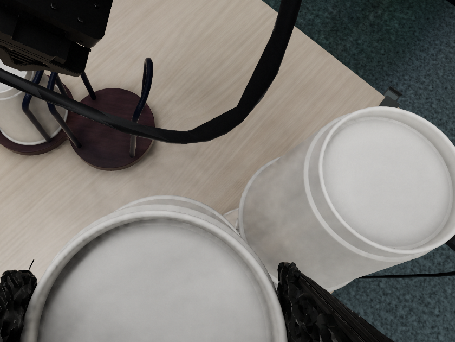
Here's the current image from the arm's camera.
Distance the end effector must still advance to draw even with the cup located at [401, 185] in mm? Digits only. 60
Work out how far the gripper fingertips are from the cup holder located at [103, 149]. Answer in mm. Digits only. 397
is the cup located at [401, 185] on the gripper's right side
Write 1 for yes and 0 for no. 1
